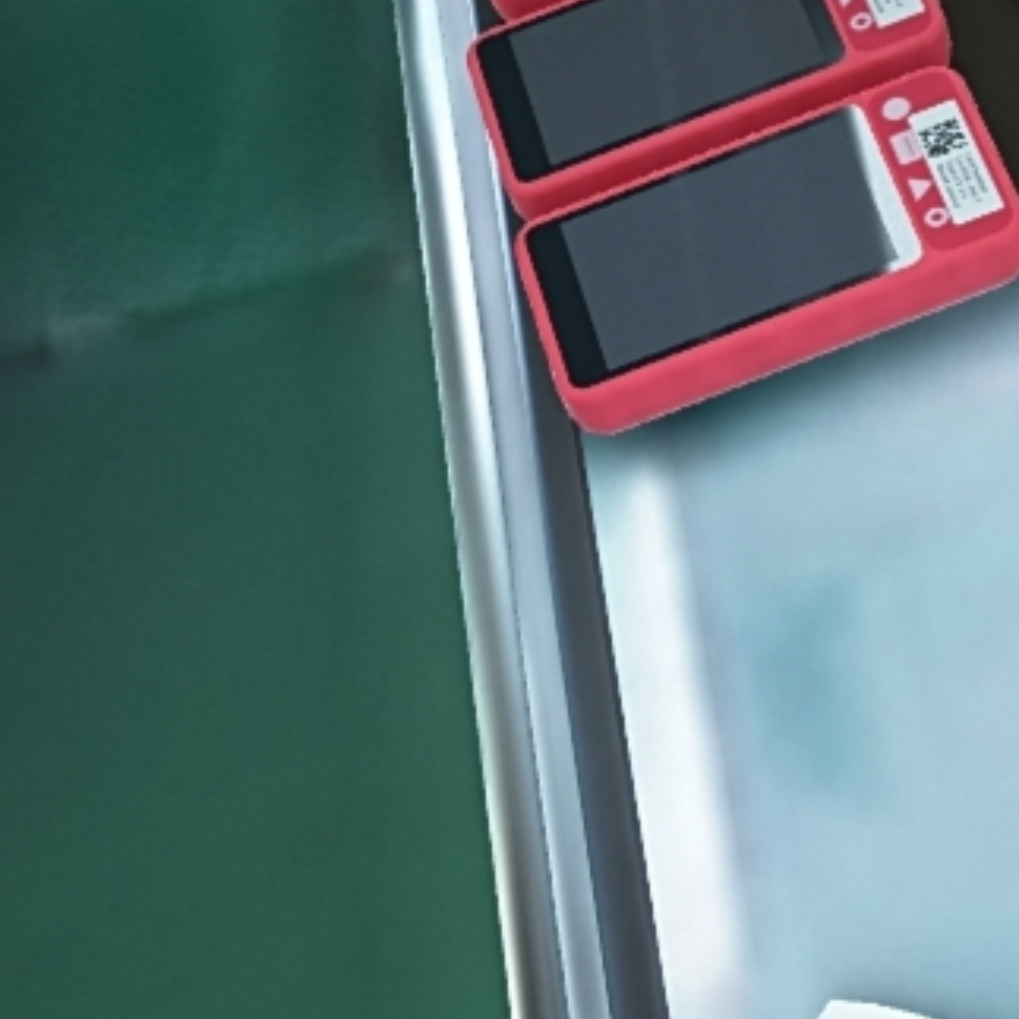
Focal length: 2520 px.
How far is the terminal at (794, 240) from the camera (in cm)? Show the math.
Real span ≈ 12.0 cm
Opposite edges: (543, 337), (1002, 161)
Span in the image = √((1002 - 543)² + (337 - 161)²) = 492 px
Distance from the camera = focal length × real span / span in the image = 2520 × 12.0 / 492 = 61.5 cm
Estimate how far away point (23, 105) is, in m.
0.751
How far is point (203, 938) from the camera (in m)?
0.594
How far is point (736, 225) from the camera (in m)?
0.623
